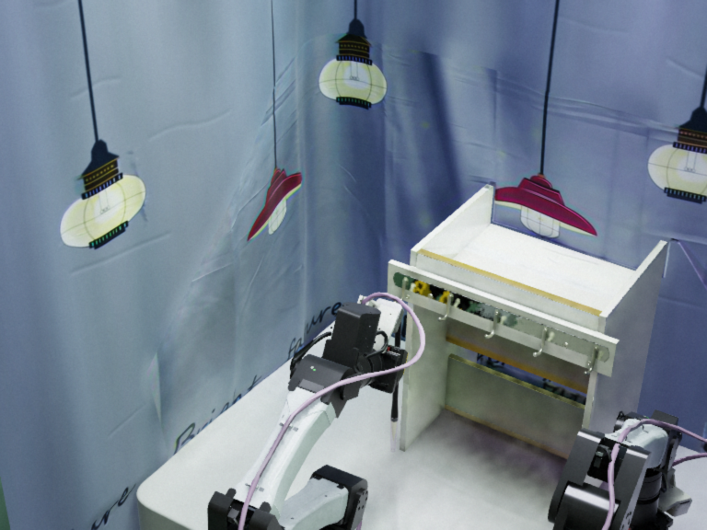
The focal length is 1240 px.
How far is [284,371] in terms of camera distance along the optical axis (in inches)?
91.69

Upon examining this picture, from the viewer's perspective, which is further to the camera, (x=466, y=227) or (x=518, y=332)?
(x=466, y=227)

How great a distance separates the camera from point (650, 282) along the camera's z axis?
1.94m

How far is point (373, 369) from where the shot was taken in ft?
5.97

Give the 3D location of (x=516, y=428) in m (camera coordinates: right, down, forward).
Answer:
(0.285, 0.285, 2.166)

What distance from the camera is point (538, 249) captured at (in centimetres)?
208.1

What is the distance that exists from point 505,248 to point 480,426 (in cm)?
33.7

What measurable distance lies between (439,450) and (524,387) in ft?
0.60

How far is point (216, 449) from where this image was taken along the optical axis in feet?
7.03

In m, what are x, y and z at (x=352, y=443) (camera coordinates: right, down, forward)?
(-0.002, 0.311, 2.160)

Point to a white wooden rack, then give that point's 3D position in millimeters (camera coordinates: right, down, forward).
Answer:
[504,272], at (246, 13, 2022)

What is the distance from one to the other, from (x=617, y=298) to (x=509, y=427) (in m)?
0.44

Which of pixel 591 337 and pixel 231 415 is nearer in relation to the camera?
pixel 591 337

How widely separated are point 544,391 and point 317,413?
0.56 m

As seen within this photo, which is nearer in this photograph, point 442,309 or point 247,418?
point 442,309

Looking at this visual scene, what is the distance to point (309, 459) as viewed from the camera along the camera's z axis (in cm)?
212.5

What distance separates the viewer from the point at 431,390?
7.088ft

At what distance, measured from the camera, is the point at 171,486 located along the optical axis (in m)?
2.07
